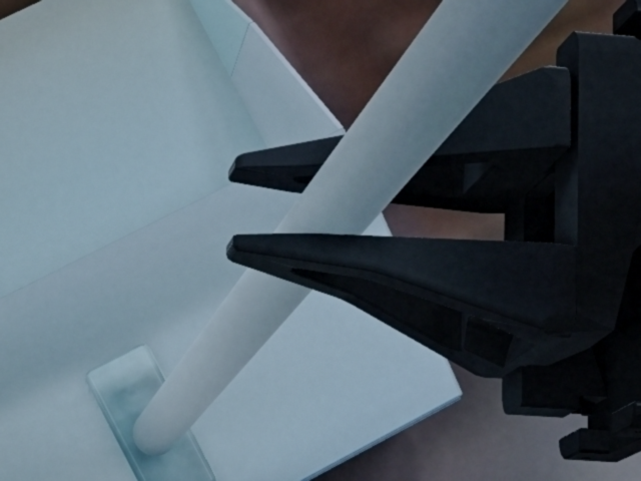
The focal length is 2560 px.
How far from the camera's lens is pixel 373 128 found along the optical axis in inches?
20.29

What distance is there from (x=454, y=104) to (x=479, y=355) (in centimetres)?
14.8

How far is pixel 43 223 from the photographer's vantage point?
1.060 m

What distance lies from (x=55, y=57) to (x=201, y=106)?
0.065m

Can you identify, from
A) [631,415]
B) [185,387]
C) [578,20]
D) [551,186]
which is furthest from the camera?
[578,20]

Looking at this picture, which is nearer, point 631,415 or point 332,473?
point 631,415

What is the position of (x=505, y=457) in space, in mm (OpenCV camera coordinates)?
(76, 89, 1058)

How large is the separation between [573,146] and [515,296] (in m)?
0.038

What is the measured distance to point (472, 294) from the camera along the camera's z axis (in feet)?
1.892

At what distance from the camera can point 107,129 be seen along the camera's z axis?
1077mm

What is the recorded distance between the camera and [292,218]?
23.86 inches

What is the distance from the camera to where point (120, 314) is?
96.2 centimetres

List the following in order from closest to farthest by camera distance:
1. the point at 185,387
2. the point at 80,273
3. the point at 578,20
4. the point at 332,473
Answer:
the point at 185,387, the point at 80,273, the point at 332,473, the point at 578,20

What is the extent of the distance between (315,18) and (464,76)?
0.663m

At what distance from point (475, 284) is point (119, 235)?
1.636 ft

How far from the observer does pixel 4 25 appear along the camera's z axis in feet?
3.572

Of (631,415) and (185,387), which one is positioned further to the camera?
(185,387)

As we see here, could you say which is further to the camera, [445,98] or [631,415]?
[631,415]

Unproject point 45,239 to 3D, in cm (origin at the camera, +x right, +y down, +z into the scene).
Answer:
(-11.3, 0.0, 105.8)

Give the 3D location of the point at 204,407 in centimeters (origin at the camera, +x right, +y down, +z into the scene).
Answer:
(-3.8, 5.5, 84.2)

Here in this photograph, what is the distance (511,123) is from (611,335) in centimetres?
6.8

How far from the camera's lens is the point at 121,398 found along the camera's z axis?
3.127 ft

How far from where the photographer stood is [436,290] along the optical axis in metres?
0.579
